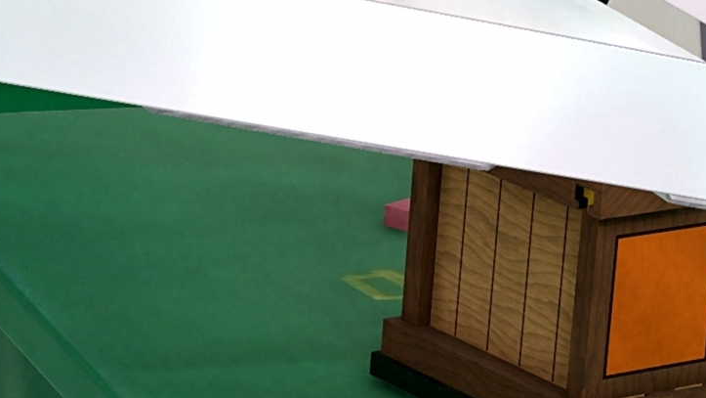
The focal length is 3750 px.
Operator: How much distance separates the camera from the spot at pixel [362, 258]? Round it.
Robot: 5 ft
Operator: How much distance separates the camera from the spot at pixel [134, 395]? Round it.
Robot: 5 ft
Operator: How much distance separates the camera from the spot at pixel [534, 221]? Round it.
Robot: 5 ft
